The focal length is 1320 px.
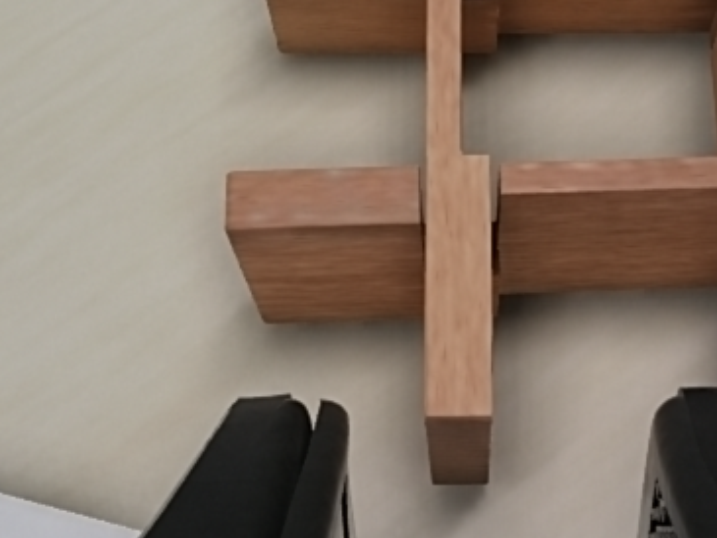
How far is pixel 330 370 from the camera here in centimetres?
14.0

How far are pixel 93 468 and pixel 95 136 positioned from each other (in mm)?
38

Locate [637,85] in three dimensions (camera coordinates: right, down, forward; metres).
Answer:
(0.032, -0.021, 0.150)

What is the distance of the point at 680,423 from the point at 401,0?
72 millimetres

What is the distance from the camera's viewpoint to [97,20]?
158mm

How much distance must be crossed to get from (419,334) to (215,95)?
0.037 meters

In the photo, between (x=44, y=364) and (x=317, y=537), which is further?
(x=44, y=364)

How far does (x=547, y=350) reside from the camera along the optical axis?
139 mm

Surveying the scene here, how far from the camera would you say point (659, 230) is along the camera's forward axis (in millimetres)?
125

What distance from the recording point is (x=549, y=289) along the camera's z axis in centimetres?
13.9

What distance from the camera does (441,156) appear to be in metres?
0.120

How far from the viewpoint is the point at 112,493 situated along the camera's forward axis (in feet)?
0.447

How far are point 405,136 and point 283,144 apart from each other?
0.045ft

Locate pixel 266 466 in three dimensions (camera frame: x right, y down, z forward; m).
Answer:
(-0.006, 0.012, 0.081)

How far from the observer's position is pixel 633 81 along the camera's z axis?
0.492 feet

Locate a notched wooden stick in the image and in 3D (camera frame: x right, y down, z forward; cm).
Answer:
[470, 228], at (1.0, -0.4, 11.7)
